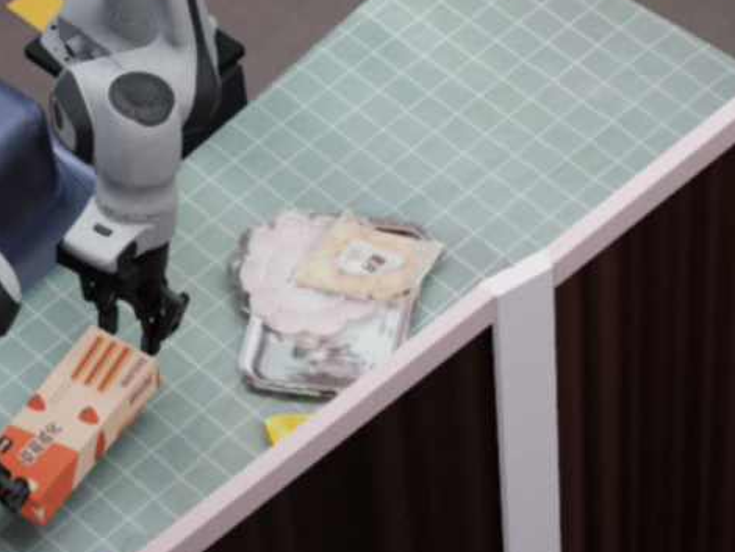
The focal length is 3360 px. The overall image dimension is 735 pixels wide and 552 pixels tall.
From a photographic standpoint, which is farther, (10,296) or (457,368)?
(10,296)

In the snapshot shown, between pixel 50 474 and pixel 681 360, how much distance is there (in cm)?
97.2

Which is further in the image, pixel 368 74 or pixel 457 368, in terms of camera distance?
pixel 368 74

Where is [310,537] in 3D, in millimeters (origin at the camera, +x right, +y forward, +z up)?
(-43, 2529, -197)

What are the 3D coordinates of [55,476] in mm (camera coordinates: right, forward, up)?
(-329, 3545, -211)

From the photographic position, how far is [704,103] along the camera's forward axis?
392.5 centimetres

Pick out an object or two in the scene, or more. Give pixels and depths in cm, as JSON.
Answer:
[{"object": "orange red snack box", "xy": [103, 388], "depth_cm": 360.8}, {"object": "pink flower-shaped plate", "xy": [266, 249], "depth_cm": 380.8}]

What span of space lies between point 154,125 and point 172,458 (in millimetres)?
427

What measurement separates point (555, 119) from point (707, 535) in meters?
0.97

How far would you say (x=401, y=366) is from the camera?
8.089 feet

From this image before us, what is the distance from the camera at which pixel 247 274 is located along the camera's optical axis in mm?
3786

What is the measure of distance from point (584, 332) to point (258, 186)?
4.275 feet

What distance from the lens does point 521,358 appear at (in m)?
2.58

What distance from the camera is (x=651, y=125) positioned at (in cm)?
390.9

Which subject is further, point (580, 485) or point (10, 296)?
point (10, 296)

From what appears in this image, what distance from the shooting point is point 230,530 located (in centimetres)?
243.4

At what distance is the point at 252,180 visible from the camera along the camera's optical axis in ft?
12.78

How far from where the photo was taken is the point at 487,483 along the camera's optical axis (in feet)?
8.82
